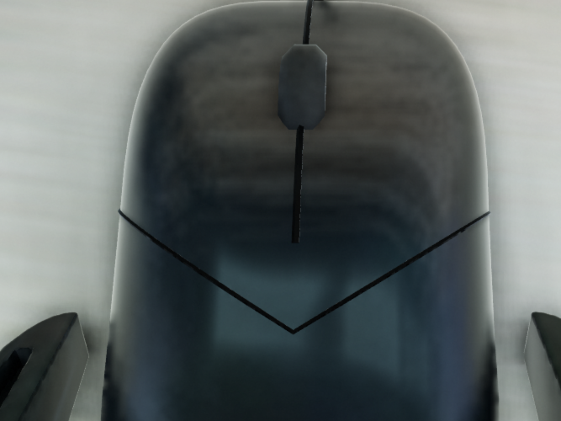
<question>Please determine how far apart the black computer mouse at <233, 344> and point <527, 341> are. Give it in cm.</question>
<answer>5</answer>
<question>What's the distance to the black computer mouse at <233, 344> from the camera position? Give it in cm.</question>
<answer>8</answer>
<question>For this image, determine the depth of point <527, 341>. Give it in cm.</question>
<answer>11</answer>
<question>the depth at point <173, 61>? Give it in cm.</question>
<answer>10</answer>
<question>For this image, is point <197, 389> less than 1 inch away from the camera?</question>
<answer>Nope.</answer>
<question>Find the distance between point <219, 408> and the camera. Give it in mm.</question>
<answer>80</answer>
